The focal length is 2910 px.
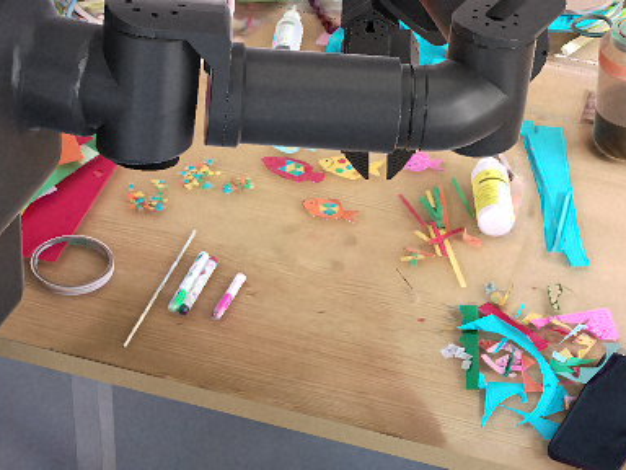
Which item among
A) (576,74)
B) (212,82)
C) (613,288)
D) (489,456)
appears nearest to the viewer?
(212,82)

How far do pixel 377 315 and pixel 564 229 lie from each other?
0.792 ft

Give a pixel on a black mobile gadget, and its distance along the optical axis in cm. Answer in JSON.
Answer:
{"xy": [608, 441], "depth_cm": 282.1}

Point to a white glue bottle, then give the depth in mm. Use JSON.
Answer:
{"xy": [483, 180], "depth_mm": 3092}

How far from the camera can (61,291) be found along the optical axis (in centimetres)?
299.9

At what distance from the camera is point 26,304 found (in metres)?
2.991

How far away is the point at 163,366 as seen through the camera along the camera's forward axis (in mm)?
2918

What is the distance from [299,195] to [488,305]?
0.270 metres

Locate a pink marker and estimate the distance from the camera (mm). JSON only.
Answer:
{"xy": [229, 292], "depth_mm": 2990}

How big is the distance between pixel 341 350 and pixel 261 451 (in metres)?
0.972

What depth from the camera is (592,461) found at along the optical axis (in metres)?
2.800

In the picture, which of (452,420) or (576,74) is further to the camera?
(576,74)

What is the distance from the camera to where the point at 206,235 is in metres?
3.077

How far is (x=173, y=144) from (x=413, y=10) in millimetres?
407

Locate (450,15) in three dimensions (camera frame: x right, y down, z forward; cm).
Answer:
(12.7, -20.2, 268.0)

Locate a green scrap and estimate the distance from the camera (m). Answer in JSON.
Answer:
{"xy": [471, 377], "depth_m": 2.902}

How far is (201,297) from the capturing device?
2.999 meters

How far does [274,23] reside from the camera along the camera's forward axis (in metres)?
3.374

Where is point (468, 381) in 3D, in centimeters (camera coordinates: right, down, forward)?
(15.5, 14.6, 289.8)

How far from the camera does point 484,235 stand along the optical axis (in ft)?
10.099

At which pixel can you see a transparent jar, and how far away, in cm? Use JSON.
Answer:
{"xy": [625, 133], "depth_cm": 314.8}

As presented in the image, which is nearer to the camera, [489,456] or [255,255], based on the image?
[489,456]
